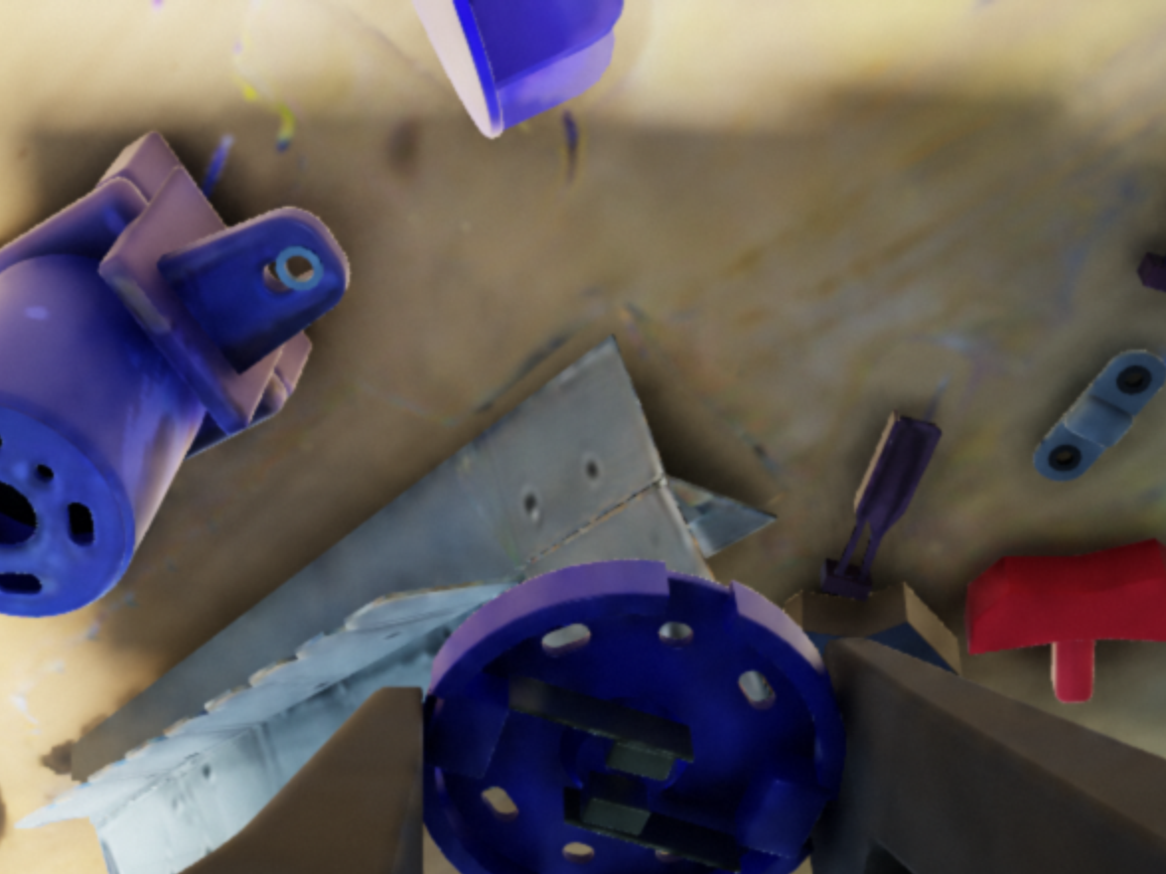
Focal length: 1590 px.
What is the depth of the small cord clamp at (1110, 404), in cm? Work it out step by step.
Real span ≈ 1.9 cm
Endpoints: (1047, 478), (1153, 355)
Apparent span = √((1153 − 1047)² + (478 − 355)²) = 162 px
Distance = focal length × real span ÷ apparent span = 1590 × 1.9 ÷ 162 = 18.6 cm
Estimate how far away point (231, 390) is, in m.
0.175
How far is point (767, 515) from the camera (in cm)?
20.0
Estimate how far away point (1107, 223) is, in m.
0.172
